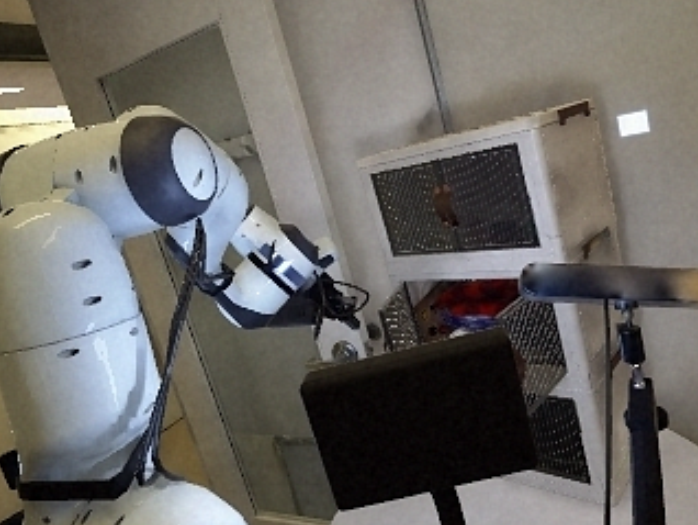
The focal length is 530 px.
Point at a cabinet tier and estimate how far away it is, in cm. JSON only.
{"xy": [560, 196], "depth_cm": 98.6}
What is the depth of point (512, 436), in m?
0.308
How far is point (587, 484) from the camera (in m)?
1.119
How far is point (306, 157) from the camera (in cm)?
145.6
